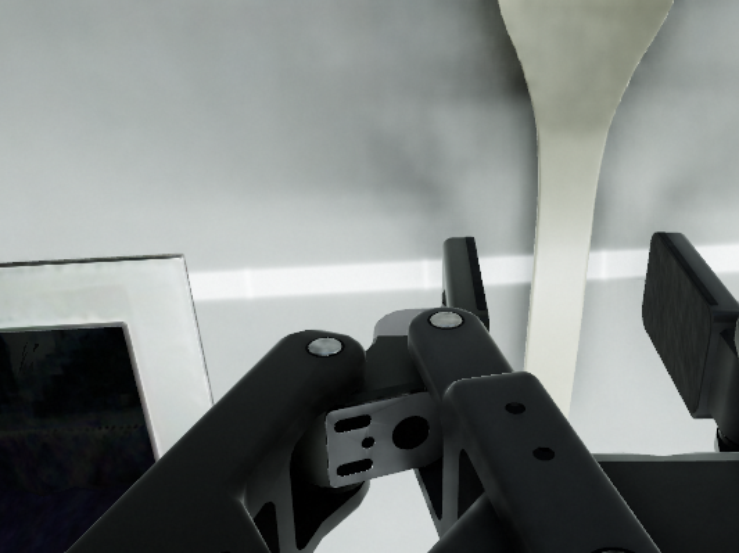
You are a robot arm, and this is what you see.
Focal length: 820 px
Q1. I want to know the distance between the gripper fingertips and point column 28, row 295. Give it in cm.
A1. 11.6 cm

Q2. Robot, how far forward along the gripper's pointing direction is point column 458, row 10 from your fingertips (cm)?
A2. 0.7 cm

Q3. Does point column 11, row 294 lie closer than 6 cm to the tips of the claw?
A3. No

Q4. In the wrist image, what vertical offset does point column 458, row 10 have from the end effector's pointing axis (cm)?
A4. Up by 5.3 cm

